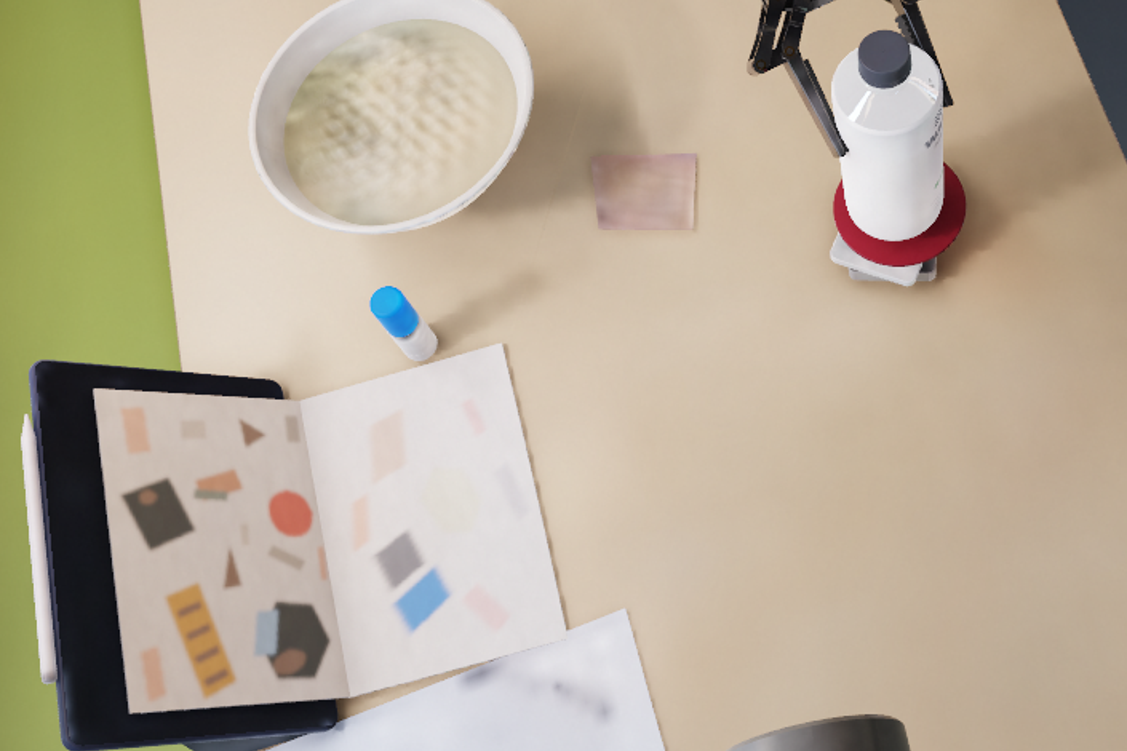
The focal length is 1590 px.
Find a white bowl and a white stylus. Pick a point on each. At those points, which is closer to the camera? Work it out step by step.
White bowl: at (354, 154), depth ≈ 113.4 cm
White stylus: at (40, 590), depth ≈ 94.4 cm
Comparison: 94.4 < 113.4
Answer: white stylus
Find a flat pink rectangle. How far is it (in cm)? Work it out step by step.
Location: (667, 203)
Edge pixels: (594, 191), (693, 191)
Span in pixels = 693 - 594 = 99 px
Physical span ≈ 7.4 cm
Depth = focal length × physical span / span in pixels = 1590 × 7.4 / 99 = 118.8 cm
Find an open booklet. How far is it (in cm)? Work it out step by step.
Location: (246, 529)
Edge pixels: (111, 555), (540, 507)
Span in pixels = √((540 - 111)² + (555 - 507)²) = 432 px
Physical span ≈ 27.1 cm
Depth = focal length × physical span / span in pixels = 1590 × 27.1 / 432 = 99.7 cm
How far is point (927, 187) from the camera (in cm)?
102.4
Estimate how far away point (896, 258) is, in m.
1.093
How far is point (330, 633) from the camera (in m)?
1.050
